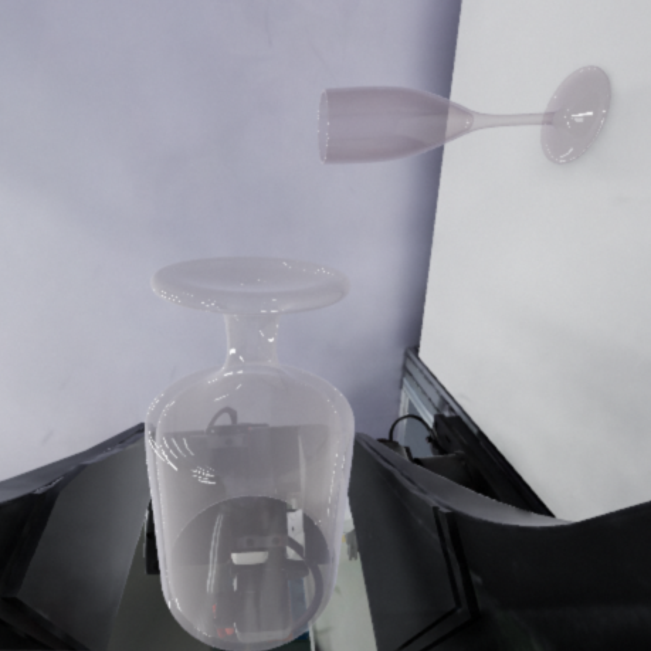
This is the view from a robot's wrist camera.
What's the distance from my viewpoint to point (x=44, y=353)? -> 0.635 m
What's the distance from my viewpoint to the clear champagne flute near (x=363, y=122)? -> 0.299 m
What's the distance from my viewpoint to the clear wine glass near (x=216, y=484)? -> 0.091 m
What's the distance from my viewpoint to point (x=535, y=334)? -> 0.409 m
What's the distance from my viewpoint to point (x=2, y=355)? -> 0.622 m
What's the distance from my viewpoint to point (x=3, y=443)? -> 0.684 m
